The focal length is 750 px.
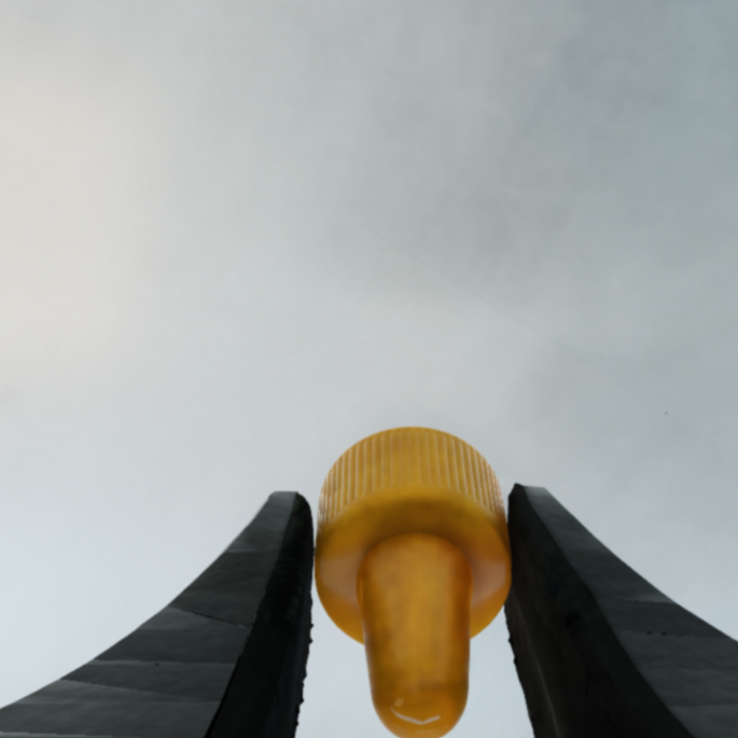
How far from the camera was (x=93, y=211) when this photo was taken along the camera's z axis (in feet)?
0.539

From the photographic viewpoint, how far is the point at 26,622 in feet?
0.655

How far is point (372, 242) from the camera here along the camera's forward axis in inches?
6.39

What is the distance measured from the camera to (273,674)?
71 mm

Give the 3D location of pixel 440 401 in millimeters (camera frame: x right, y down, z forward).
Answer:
(17, 7, 173)

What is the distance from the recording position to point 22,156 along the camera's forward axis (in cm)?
16.2

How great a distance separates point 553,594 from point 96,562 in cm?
14.0

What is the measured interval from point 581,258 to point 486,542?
0.078 m

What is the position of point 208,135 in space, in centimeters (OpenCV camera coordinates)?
(-3.3, -4.8, 15.7)

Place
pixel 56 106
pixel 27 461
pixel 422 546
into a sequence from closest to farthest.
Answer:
pixel 422 546, pixel 56 106, pixel 27 461

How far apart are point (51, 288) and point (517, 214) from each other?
10.4 centimetres

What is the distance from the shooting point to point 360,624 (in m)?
0.113

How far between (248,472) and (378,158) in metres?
0.079

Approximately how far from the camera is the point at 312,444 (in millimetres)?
178

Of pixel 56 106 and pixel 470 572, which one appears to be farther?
pixel 56 106

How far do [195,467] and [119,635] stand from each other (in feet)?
0.176

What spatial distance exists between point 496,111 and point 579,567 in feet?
0.324

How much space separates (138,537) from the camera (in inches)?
7.46

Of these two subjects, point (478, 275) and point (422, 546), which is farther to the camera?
point (478, 275)

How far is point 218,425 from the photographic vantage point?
178 millimetres

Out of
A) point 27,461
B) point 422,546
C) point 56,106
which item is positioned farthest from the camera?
point 27,461

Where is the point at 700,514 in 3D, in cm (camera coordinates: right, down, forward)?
(8.1, 3.5, 17.8)

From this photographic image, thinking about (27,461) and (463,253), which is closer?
(463,253)
